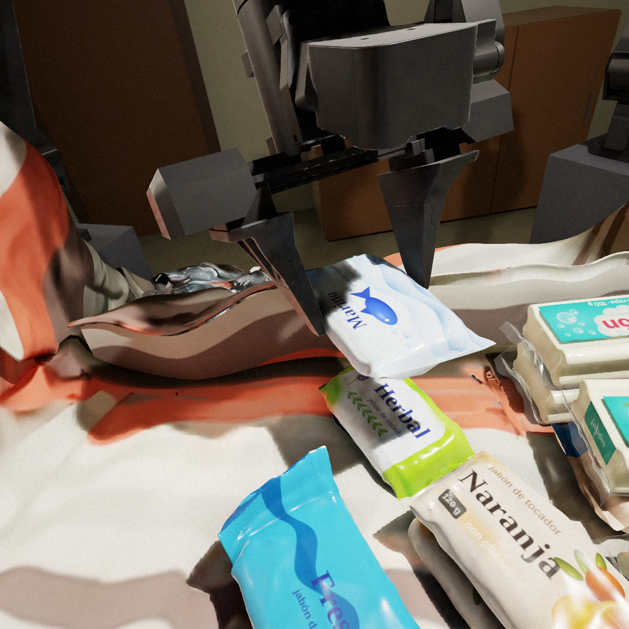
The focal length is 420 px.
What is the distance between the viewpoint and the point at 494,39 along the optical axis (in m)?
0.147

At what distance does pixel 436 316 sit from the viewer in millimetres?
218

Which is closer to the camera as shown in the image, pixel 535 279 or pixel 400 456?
pixel 400 456

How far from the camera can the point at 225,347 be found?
1.106 feet

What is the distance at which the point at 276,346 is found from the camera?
349mm

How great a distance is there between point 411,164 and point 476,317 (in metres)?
0.151

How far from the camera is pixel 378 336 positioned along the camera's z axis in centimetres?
20.8

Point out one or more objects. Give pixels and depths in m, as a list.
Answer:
- blue-white soap bar (374, 308): 0.224 m
- light blue soap bar (276, 554): 0.193 m

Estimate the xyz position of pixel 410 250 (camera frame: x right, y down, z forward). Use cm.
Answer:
(5.6, -3.8, 24.7)

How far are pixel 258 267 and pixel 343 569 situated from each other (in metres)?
0.471

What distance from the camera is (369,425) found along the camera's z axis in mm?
271

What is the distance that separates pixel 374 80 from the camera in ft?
0.438

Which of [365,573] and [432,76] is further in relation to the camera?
[365,573]

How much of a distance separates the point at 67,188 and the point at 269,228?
1.577 feet

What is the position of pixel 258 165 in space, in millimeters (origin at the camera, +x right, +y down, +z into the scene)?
(-26, -70, 198)

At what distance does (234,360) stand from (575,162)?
1.849 feet

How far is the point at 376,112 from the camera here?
0.139 m

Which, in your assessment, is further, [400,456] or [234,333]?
[234,333]
